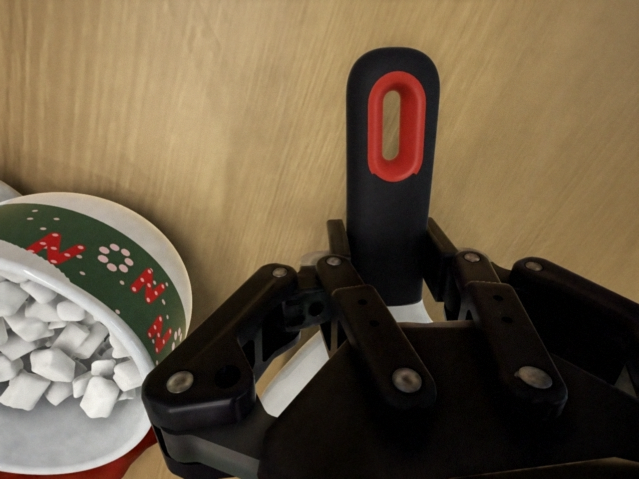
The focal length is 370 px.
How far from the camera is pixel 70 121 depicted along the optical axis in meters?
0.186

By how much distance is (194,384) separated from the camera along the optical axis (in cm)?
7.9

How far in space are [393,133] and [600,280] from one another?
177 mm

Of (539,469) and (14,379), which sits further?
(14,379)

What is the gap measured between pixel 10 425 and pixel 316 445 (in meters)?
0.198

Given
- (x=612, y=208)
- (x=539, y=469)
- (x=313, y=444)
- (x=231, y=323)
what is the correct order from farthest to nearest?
(x=612, y=208)
(x=231, y=323)
(x=313, y=444)
(x=539, y=469)

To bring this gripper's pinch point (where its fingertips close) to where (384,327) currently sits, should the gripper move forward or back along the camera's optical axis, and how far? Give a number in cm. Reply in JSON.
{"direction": "back", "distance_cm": 8.5}

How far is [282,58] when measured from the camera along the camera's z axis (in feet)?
0.579

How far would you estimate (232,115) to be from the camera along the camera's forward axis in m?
0.188

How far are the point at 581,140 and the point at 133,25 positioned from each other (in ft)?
0.773

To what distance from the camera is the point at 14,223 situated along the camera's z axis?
140 mm

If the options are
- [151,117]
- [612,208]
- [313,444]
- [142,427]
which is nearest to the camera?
[313,444]

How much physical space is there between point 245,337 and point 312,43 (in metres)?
0.143

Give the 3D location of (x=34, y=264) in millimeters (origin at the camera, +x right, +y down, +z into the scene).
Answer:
(-97, 8, 125)

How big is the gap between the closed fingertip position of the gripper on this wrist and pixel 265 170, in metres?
0.074

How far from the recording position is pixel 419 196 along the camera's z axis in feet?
0.467

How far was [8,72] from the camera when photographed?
6.88 inches

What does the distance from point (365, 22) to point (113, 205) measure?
149mm

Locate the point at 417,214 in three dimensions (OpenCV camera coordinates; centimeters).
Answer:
(3.9, -1.0, 14.5)

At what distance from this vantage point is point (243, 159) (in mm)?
198

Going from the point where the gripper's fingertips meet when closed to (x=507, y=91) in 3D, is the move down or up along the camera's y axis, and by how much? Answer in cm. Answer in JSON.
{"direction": "up", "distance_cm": 7.4}

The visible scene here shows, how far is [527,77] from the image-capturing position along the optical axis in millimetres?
185

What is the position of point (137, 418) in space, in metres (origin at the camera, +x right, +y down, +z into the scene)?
(-0.087, 0.085, 0.174)

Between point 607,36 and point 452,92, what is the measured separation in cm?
7.6

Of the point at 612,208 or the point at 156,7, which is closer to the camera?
the point at 156,7

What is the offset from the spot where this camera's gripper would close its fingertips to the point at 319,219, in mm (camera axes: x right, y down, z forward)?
(-27, -11, 45)

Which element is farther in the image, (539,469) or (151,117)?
(151,117)
